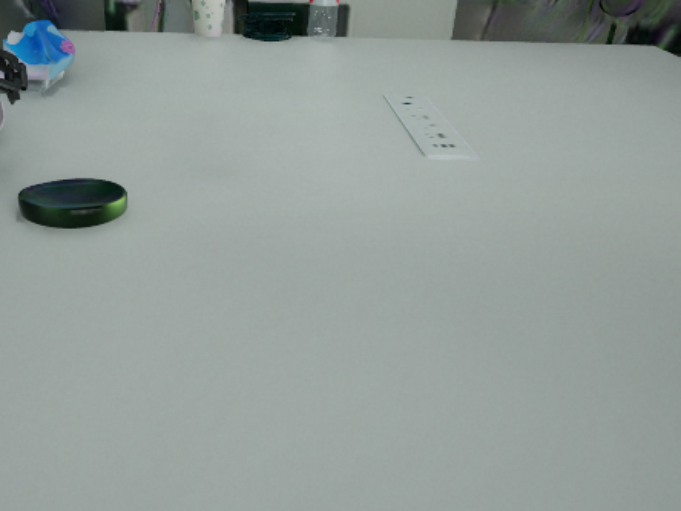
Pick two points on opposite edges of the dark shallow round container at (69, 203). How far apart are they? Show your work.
Real span: about 9.9 cm
Opposite edges: (18, 203), (126, 203)
Apparent span = 126 - 18 = 108 px
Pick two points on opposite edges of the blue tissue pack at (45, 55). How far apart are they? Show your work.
Real span: about 8.0 cm
Opposite edges: (23, 29), (59, 72)
Apparent span = sqrt((59 - 23)^2 + (72 - 29)^2) = 56 px
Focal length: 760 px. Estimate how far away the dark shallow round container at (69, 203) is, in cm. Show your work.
Distance from the camera = focal length * real span / apparent span = 760 * 9.9 / 108 = 69.7 cm
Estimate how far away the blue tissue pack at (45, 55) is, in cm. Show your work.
Distance from the camera = focal length * real span / apparent span = 760 * 8.0 / 56 = 108.6 cm
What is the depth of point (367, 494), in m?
0.411
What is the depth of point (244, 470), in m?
0.425
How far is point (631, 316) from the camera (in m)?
0.585
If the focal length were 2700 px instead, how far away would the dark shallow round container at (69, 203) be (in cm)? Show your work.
Distance from the camera = focal length * real span / apparent span = 2700 * 9.9 / 108 = 247.5 cm
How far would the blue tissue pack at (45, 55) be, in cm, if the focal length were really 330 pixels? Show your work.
Distance from the camera = focal length * real span / apparent span = 330 * 8.0 / 56 = 47.1 cm
